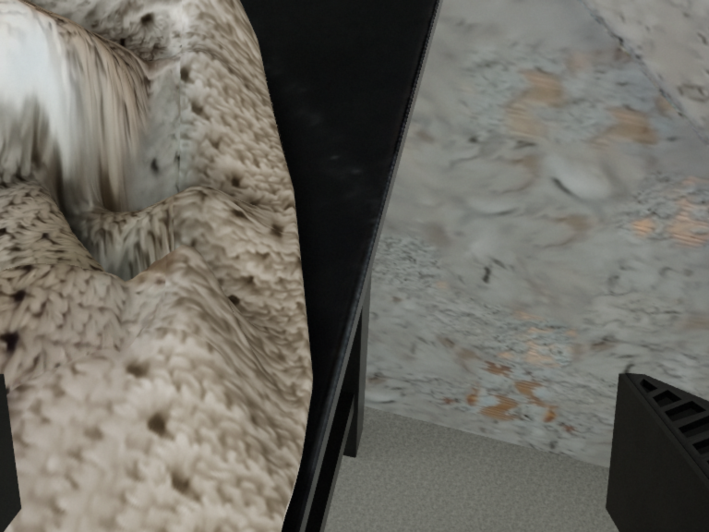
Between pixel (570, 30) and pixel (655, 388), the lens is nearest to pixel (655, 388).
Of pixel (570, 504) and pixel (39, 312), the more distant from the viewpoint is pixel (570, 504).
Pixel (230, 283) has a depth from the camera of 299 millimeters.
Seen from the camera, pixel (101, 192) lies at a depth of 297 millimeters.
The depth at pixel (553, 432) is 1019 millimeters.
